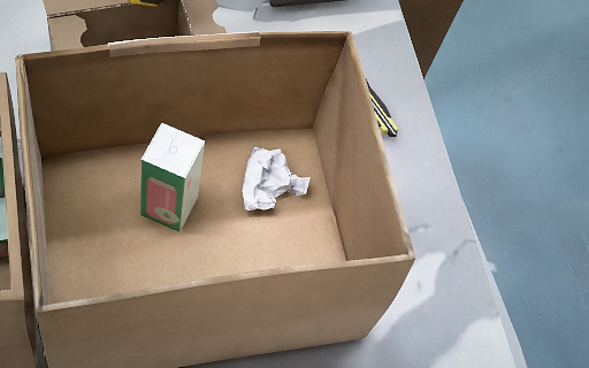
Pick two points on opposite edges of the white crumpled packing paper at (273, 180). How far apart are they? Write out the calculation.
Physical span: about 10.0 cm
Endpoints: (245, 178), (308, 184)
Span in the image = sqrt((308 - 245)^2 + (184 - 178)^2) = 63 px
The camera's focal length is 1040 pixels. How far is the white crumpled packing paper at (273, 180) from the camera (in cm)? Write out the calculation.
Depth = focal length * physical span / span in the image = 1040 * 10.0 / 63 = 165.1 cm
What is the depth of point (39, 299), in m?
1.220
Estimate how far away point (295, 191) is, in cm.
164.1
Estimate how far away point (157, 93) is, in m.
1.549
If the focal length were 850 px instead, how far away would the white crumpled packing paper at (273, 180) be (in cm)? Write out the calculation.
Depth = focal length * physical span / span in the image = 850 * 10.0 / 63 = 134.9 cm
